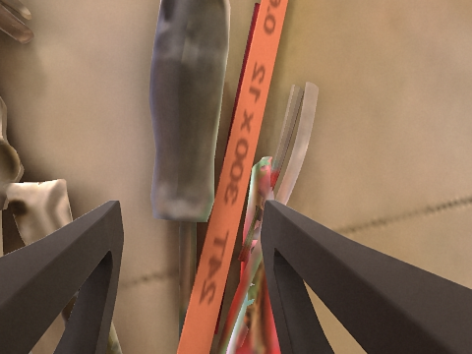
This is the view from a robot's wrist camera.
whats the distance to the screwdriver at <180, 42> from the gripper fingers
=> 7 cm.
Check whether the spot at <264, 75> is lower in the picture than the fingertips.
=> No.
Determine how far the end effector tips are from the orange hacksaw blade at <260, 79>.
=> 10 cm.
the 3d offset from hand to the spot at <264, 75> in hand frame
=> 4 cm right / 2 cm up / 9 cm forward.
